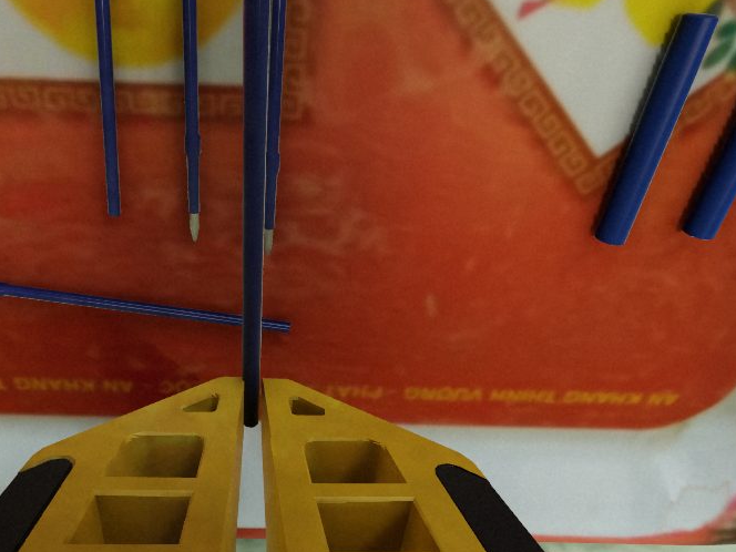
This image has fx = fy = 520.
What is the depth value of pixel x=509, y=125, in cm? As far as I can tell, pixel x=509, y=125 is 13.0 cm from the camera.
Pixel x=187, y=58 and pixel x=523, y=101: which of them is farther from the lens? Checking pixel x=187, y=58 against pixel x=523, y=101, the farther from the camera turns out to be pixel x=523, y=101.
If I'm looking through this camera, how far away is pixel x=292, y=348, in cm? The range from the camera to pixel x=292, y=348 is 15.7 cm.
